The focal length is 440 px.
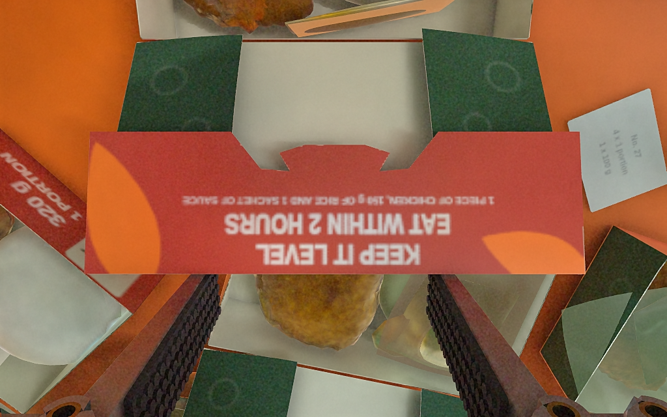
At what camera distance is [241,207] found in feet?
0.519

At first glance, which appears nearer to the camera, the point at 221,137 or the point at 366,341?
the point at 221,137

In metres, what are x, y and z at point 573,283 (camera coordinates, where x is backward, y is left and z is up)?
(-0.292, -0.161, -0.050)

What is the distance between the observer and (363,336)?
0.290 meters

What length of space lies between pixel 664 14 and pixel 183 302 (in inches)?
11.26

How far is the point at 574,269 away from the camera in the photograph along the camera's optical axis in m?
0.156

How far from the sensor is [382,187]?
0.159 metres

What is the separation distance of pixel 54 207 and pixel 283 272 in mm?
172

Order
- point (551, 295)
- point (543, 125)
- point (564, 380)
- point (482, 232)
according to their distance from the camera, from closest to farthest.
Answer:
point (482, 232), point (543, 125), point (564, 380), point (551, 295)

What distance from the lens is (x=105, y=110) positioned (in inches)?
10.10

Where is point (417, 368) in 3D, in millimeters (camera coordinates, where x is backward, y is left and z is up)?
(-273, -52, -100)

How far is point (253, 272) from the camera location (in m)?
0.156

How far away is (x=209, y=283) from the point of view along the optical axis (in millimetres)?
156

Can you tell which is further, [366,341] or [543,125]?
[366,341]

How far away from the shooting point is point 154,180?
15.9cm

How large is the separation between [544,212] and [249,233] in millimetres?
107
